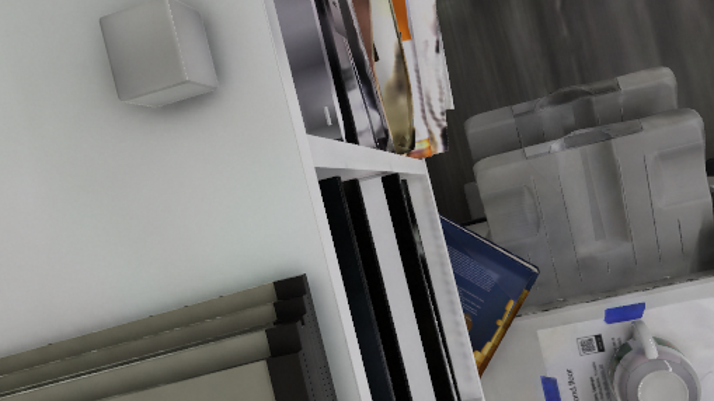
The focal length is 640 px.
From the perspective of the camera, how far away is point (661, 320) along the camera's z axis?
3.218 feet

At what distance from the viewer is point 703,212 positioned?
101.7 centimetres

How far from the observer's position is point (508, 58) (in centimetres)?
197.6

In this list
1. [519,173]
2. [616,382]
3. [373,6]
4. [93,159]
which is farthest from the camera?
[519,173]

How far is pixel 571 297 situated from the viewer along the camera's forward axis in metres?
1.114

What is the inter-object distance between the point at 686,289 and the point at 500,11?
48.56 inches

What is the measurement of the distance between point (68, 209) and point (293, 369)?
135 mm

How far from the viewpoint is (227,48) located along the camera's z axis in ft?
0.892

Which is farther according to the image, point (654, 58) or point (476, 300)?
point (654, 58)

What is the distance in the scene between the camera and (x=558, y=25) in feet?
6.357

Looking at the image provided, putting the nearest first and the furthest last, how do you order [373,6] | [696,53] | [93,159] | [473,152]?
1. [93,159]
2. [373,6]
3. [473,152]
4. [696,53]

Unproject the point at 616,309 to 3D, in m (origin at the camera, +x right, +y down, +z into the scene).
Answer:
(0.401, 0.168, 0.994)

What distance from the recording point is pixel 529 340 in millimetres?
1025

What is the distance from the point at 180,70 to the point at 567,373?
3.033 feet

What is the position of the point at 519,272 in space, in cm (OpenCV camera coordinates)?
(24.8, 11.0, 98.0)

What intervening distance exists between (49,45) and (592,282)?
98.6 centimetres

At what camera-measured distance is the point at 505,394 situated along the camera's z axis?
40.84 inches

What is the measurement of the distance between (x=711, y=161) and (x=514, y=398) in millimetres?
1191

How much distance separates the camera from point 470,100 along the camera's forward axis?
2009mm

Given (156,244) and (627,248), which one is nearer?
(156,244)

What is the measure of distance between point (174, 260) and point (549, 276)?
915mm

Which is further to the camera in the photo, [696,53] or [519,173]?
[696,53]

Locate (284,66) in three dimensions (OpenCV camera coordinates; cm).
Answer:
(-3.1, -5.7, 27.2)
